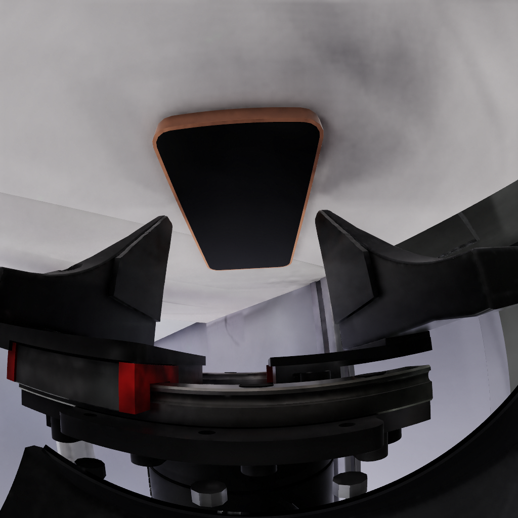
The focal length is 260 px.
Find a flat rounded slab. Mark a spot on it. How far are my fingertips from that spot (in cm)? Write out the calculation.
Where the fingertips would meet: at (241, 208), depth ≈ 14.2 cm
Flat rounded slab: at (209, 166), depth ≈ 11.7 cm
Forward = object depth - fingertip depth = 11.7 - 14.2 = -2.5 cm
Right of the fingertips ≈ -1.4 cm
Down from the fingertips ≈ -1.7 cm
Distance = sqrt(forward^2 + right^2 + down^2) = sqrt((-2.5)^2 + (-1.4)^2 + (-1.7)^2) = 3.3 cm
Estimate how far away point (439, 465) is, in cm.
0.9
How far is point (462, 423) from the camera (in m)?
0.644
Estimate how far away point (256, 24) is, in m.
0.063
